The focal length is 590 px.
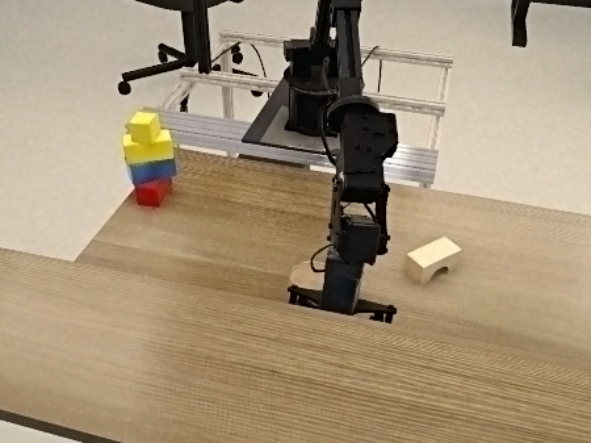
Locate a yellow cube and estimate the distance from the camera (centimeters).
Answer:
[150,124], 74.1 centimeters

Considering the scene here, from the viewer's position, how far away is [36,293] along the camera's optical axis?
487 mm

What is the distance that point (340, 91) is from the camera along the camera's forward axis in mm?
560

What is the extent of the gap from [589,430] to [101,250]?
0.561 meters

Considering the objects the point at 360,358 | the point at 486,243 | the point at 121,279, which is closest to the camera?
the point at 360,358

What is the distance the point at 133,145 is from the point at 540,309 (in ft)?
1.735

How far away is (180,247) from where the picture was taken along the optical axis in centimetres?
73.6

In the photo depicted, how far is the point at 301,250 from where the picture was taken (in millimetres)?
737

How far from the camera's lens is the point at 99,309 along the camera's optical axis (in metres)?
0.474

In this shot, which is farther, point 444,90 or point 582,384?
point 444,90

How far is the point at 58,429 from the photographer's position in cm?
39.3

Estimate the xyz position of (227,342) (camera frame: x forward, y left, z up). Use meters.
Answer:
(0.450, 0.052, -0.093)

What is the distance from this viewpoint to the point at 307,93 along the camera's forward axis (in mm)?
886

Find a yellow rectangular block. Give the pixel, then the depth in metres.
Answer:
[147,153], 0.767 metres

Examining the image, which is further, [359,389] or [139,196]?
[139,196]

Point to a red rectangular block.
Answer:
[153,195]

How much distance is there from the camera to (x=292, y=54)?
876mm

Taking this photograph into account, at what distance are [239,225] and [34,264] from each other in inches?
11.96

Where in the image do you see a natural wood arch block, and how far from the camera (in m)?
(445, 256), 0.688 m

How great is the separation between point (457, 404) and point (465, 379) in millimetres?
24

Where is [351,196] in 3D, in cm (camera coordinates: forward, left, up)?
(51.9, -4.9, 2.2)
